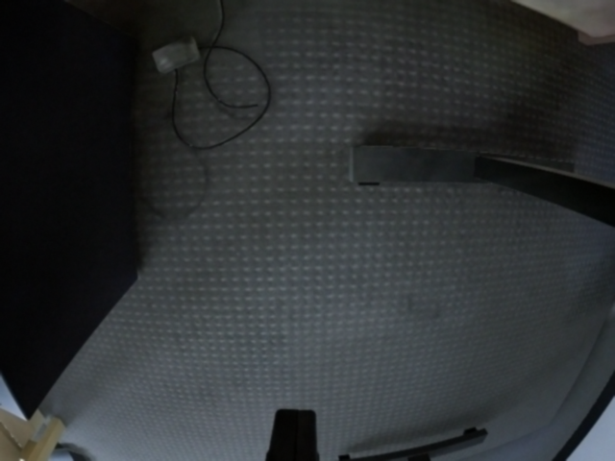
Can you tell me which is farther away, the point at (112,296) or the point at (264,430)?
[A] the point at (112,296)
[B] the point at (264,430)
B

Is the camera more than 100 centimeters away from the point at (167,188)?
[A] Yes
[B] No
B

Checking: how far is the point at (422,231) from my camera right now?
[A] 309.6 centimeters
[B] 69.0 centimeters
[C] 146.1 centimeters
B

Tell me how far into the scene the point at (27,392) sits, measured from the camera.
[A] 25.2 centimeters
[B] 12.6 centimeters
A

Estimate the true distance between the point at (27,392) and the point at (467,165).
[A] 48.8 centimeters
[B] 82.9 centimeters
B

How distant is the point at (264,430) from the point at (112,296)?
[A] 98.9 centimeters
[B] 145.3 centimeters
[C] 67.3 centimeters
C

